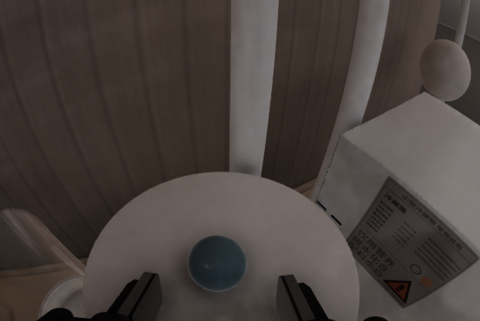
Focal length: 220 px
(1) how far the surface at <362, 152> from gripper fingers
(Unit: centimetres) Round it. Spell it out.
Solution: eighteen centimetres
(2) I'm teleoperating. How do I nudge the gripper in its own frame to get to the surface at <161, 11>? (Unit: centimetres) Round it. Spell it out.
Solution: left: nine centimetres / up: twenty-six centimetres / forward: seventeen centimetres
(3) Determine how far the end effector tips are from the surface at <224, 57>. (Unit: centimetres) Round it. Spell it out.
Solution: thirty-four centimetres
